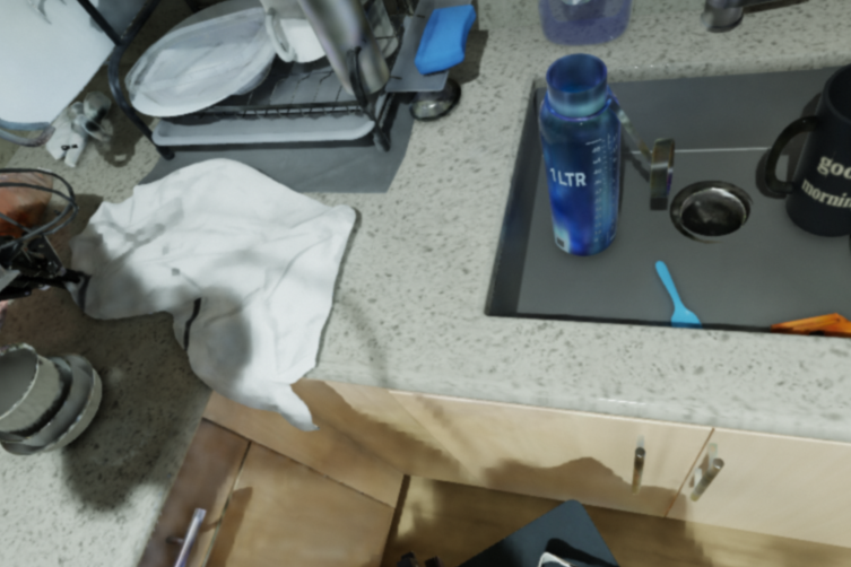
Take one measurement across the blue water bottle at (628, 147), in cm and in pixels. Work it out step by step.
True size ≈ 15.0 cm
Endpoints: (543, 159), (674, 142)
Size in the image = √((674 − 543)² + (159 − 142)²) = 132 px
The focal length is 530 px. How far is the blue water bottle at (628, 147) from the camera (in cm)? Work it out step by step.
Depth = focal length × true size ÷ size in the image = 530 × 15.0 ÷ 132 = 60.2 cm
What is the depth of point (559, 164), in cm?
63.0
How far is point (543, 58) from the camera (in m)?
0.768
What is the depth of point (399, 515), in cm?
139.9
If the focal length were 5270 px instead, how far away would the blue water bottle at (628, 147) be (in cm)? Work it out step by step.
Depth = focal length × true size ÷ size in the image = 5270 × 15.0 ÷ 132 = 598.9 cm
